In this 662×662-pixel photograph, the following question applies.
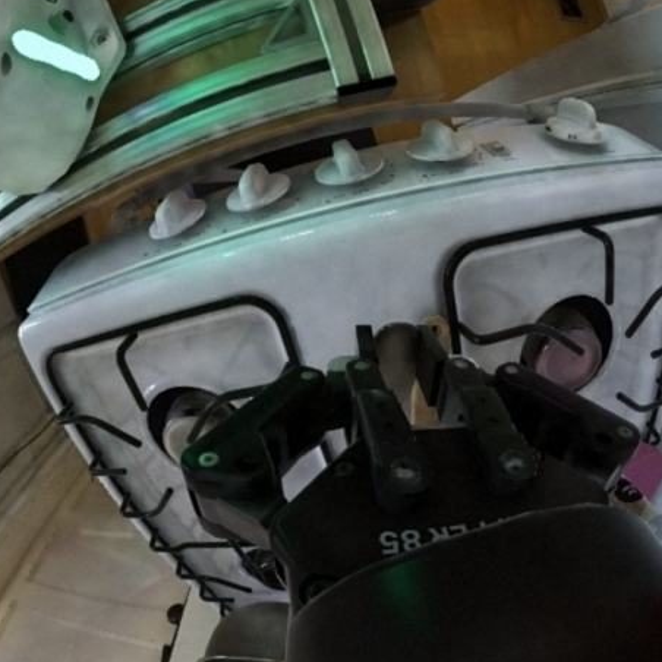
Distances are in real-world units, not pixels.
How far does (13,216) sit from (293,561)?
13.00 inches

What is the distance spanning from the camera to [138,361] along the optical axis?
28.4cm

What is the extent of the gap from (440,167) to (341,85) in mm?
95

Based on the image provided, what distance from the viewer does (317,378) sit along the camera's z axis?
0.395 feet

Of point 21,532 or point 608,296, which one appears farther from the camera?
point 21,532

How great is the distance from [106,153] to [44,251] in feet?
4.405

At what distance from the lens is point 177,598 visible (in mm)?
722

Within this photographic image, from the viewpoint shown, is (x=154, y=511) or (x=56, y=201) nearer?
(x=56, y=201)

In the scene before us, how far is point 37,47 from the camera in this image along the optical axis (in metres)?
0.108

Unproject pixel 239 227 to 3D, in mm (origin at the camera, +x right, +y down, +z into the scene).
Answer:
(-65, -72, 250)

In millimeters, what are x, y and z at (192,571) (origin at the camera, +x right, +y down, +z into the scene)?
(-174, 305, 380)

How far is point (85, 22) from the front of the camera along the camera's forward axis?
152 millimetres

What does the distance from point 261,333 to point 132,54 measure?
0.226 metres

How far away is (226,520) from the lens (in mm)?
83

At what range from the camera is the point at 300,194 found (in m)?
0.263

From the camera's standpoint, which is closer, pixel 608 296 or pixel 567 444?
pixel 567 444

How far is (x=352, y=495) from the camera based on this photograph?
7.8cm
